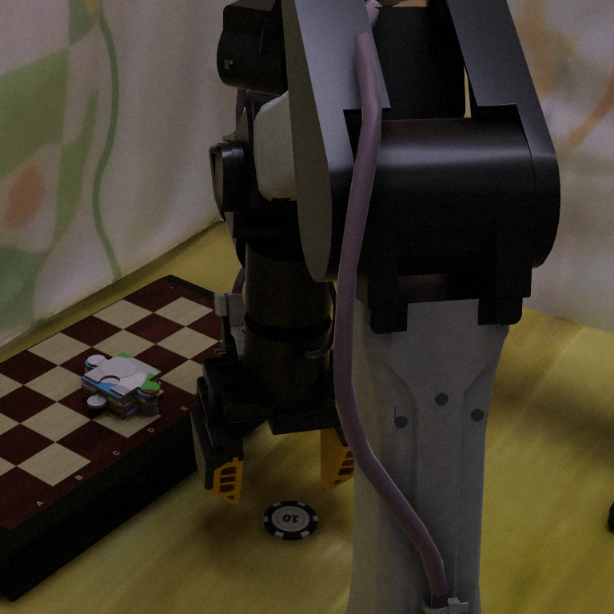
depth of point column 329, row 438
(Unit: cm)
Answer:
83.1
From where this photo was taken, how far away is the round chip at column 304, row 519, in cm?
Answer:
85.9
How far do you reckon the round chip at column 304, row 519 is from point column 31, row 517, in cm?
Answer:
19.6
the depth at point column 442, row 520, in cm?
Answer:
48.6
Which has more distance from the camera: point column 341, row 412 or point column 259, row 484?
Answer:
point column 259, row 484
Distance from camera: which is greater, point column 549, row 382 or point column 234, row 200?
Answer:
point column 549, row 382
Please estimate how far point column 549, row 382 lies from point column 341, row 412. (Unit: cm)
Answer:
62.7
